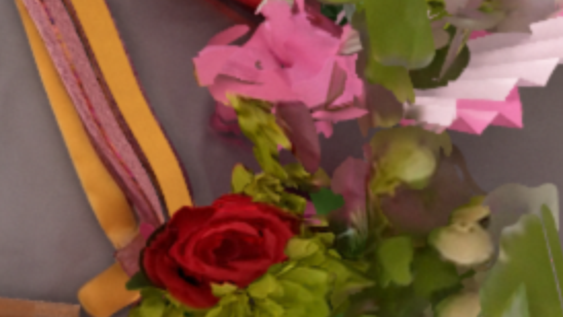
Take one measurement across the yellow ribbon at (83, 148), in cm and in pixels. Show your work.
Physical size: about 13.8 cm
Edge pixels: (22, 25), (131, 242)
Size in the image = sqrt((131 - 22)^2 + (242 - 25)^2) = 243 px
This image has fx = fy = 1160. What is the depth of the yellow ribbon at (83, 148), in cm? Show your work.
Distance from the camera = focal length * physical size / size in the image = 1160 * 13.8 / 243 = 65.9 cm
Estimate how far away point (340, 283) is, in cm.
47.3
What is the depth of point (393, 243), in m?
0.480
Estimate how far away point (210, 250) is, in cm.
50.0
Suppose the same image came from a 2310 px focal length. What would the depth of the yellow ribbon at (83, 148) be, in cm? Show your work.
Distance from the camera = focal length * physical size / size in the image = 2310 * 13.8 / 243 = 131.2 cm
